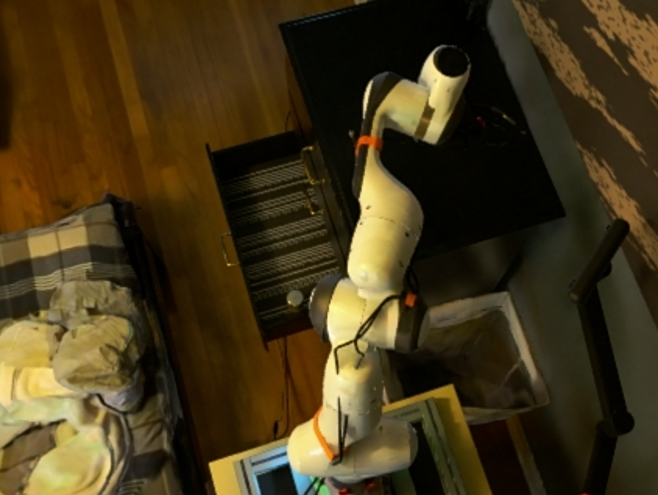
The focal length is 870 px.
Q: Distance between the point at 247,473 and the clothes seen at 83,356 please
Roughly is fine.
A: 2ft
Q: Which lies at the greater depth: the clothes seen at 83,356 or the point at 557,116?
A) the point at 557,116
B) the clothes seen at 83,356
A: B
Q: Which object, the point at 284,472 or the point at 587,2, has more distance to the camera?
A) the point at 587,2
B) the point at 284,472
A: B
